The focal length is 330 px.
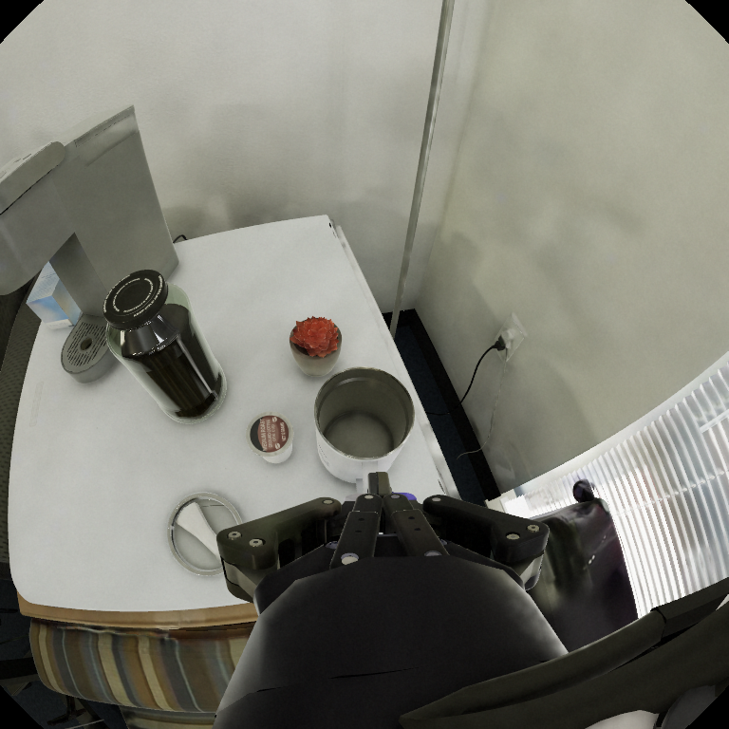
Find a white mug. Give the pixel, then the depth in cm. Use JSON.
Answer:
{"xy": [345, 405], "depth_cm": 36.7}

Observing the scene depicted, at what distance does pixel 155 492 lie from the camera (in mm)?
312

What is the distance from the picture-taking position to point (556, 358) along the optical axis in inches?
24.25

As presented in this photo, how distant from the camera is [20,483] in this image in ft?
0.890

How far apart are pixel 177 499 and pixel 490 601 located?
36.8 centimetres

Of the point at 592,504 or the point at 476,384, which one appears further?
the point at 476,384

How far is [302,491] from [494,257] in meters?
0.685

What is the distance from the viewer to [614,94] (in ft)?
0.956

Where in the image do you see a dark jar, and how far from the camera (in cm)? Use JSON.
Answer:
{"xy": [177, 350], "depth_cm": 26.7}

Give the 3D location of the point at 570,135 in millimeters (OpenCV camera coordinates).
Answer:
(364, -404, 412)

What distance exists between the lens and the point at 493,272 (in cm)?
76.4

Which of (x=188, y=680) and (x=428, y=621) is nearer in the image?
(x=428, y=621)

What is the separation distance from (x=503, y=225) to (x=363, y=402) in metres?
0.574

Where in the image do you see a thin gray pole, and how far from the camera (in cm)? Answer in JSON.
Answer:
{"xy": [436, 74], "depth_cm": 30.8}

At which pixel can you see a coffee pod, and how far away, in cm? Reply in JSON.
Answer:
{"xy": [271, 438], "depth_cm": 31.8}

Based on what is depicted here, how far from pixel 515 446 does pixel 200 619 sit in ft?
2.627

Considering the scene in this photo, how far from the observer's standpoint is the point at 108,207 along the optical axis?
302 millimetres

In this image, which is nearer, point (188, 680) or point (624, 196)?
point (188, 680)

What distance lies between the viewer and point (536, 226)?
1.899 ft

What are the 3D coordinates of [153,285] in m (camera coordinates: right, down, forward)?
(-0.182, -0.068, 0.243)

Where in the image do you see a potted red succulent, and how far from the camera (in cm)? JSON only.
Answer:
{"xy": [312, 340], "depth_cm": 36.1}

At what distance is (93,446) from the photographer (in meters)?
0.326
